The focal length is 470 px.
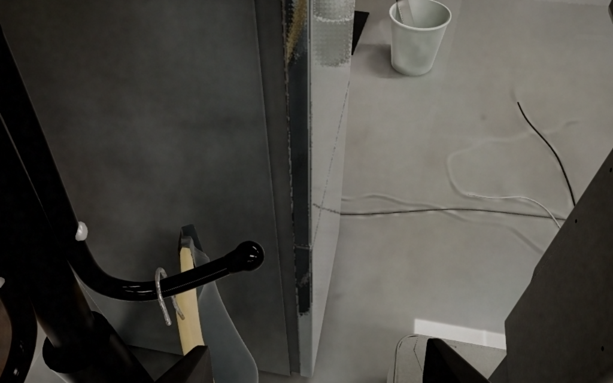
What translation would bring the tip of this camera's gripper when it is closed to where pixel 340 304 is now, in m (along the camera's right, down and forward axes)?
(0.103, 0.307, 1.344)

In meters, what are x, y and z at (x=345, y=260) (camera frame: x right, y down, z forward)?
(0.129, 0.226, 1.558)

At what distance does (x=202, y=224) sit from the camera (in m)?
0.816

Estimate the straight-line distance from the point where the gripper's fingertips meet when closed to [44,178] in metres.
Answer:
0.198

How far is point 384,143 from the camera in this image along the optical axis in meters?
1.914

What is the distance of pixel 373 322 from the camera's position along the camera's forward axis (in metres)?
1.413

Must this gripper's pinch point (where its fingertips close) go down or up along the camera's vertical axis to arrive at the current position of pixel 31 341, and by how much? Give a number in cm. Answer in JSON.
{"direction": "down", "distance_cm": 5.4}

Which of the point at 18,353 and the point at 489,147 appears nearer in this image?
the point at 18,353

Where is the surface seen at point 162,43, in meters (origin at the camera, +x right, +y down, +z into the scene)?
(-0.167, -0.171, 0.548)

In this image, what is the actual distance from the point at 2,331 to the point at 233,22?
857 millimetres

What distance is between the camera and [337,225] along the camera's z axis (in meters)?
1.446

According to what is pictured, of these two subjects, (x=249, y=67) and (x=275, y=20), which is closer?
(x=275, y=20)

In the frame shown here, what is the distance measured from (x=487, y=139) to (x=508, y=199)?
319mm

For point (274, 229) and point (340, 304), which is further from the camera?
point (340, 304)

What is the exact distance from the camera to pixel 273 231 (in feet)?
2.594

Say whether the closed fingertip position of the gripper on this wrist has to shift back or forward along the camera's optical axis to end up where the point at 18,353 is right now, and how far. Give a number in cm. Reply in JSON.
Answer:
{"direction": "forward", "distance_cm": 18.1}

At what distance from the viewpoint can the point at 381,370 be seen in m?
1.320

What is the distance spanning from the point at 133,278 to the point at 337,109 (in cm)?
57.0

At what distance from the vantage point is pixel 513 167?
1.814 m

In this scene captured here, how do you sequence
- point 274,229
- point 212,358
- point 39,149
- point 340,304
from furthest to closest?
point 340,304, point 274,229, point 212,358, point 39,149

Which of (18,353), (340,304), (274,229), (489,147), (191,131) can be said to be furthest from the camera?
(489,147)

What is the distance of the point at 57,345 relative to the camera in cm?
33.9

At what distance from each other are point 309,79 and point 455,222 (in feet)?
4.062

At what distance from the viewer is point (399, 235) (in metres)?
1.618

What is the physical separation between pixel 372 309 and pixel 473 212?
536mm

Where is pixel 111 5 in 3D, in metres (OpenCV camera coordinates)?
(-0.215, -0.205, 0.523)

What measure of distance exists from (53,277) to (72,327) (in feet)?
0.180
